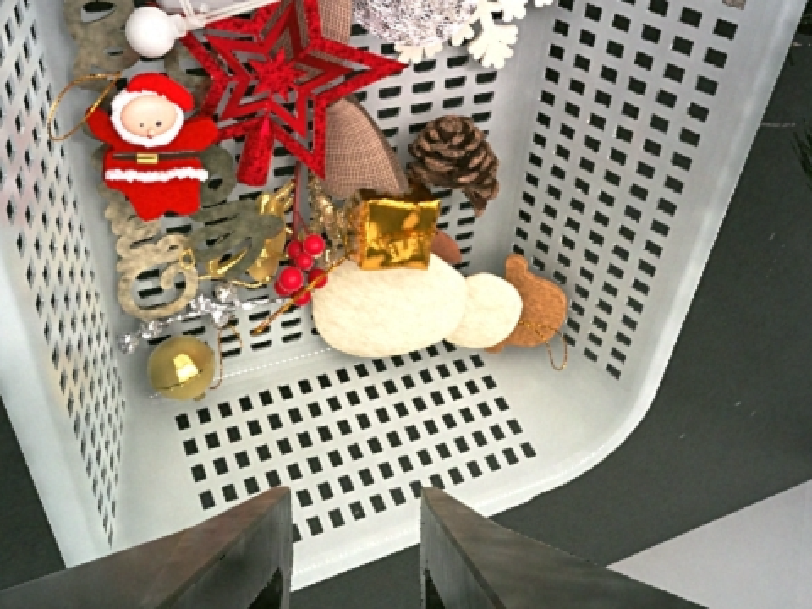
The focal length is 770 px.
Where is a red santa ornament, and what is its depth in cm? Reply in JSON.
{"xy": [139, 149], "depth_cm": 28.0}
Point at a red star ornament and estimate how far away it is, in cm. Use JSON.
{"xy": [278, 78], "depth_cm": 28.6}
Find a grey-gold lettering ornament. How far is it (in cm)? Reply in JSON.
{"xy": [132, 269], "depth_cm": 32.3}
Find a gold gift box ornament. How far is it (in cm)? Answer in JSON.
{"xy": [376, 217], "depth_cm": 32.5}
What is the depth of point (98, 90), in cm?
27.2
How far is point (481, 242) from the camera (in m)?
0.41
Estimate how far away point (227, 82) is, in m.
0.28
